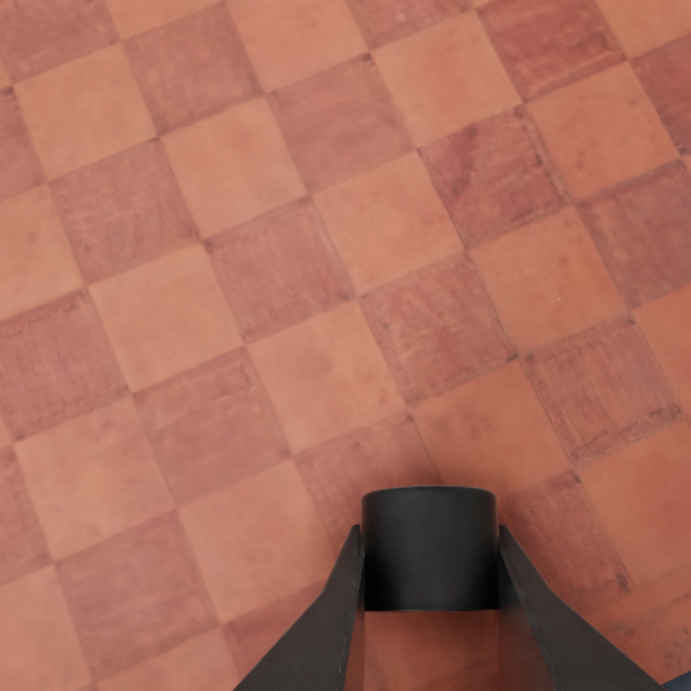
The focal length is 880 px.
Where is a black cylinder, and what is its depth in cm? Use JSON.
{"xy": [448, 570], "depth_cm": 17.0}
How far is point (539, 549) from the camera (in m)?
0.20
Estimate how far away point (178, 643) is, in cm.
19.8
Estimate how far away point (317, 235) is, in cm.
21.8
